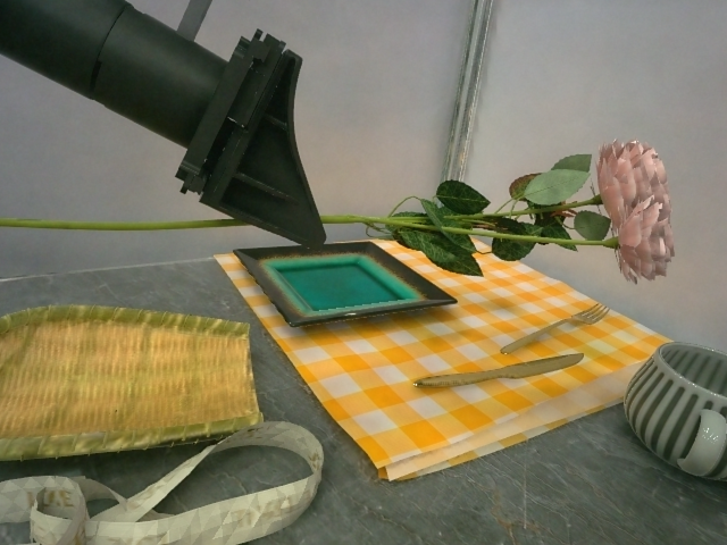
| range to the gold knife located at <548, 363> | 50 cm |
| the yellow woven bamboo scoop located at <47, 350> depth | 39 cm |
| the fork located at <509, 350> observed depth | 51 cm |
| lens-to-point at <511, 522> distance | 31 cm |
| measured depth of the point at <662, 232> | 29 cm |
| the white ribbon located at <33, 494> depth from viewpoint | 27 cm |
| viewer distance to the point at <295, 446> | 35 cm |
